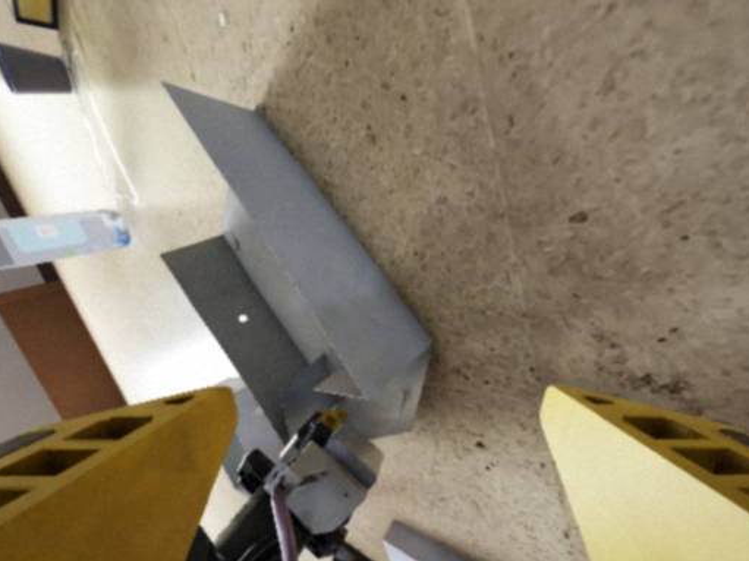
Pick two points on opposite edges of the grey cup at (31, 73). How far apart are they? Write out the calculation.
Physical span ≈ 7.6 cm
Endpoints: (27, 94), (37, 51)
Span in pixels = √((37 − 27)² + (94 − 51)²) = 44 px
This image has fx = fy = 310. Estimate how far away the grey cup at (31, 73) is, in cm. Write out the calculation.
Distance = focal length × physical span / span in pixels = 310 × 7.6 / 44 = 53.5 cm
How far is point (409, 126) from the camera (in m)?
0.21
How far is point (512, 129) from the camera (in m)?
0.17
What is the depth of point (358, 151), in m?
0.24
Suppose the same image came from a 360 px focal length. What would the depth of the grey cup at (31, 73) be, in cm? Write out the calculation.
Distance = focal length × physical span / span in pixels = 360 × 7.6 / 44 = 62.2 cm
